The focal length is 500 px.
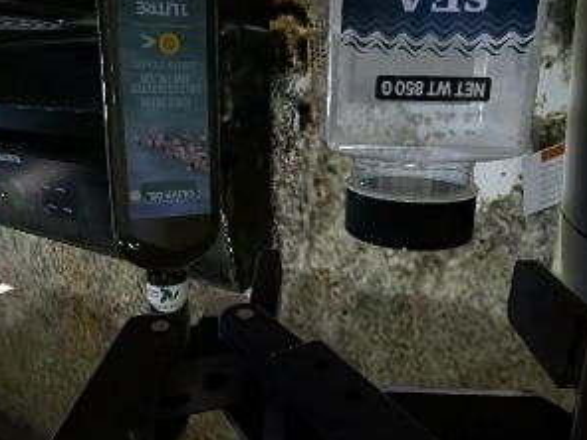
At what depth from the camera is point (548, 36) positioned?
0.41 m

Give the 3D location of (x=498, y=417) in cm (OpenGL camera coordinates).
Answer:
(3.7, -3.5, -9.1)

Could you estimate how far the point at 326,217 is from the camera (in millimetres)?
561

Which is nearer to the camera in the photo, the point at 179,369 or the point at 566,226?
the point at 179,369

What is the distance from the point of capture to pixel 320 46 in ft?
1.70

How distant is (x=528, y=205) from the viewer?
413 millimetres

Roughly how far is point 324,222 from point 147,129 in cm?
28.6

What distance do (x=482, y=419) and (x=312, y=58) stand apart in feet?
1.58

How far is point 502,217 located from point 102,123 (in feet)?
1.56

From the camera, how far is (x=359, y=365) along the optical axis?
584 mm

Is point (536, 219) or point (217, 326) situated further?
point (536, 219)

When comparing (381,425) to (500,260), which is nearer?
(381,425)

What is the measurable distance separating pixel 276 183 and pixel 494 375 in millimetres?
305

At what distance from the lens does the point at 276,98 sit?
56.0 cm

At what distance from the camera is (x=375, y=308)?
55.5 cm

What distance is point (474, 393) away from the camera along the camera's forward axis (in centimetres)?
9.7

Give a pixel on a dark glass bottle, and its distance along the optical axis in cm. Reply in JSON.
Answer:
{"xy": [145, 12], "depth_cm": 29.7}

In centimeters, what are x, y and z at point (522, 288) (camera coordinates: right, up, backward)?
(7.0, -2.1, -15.4)
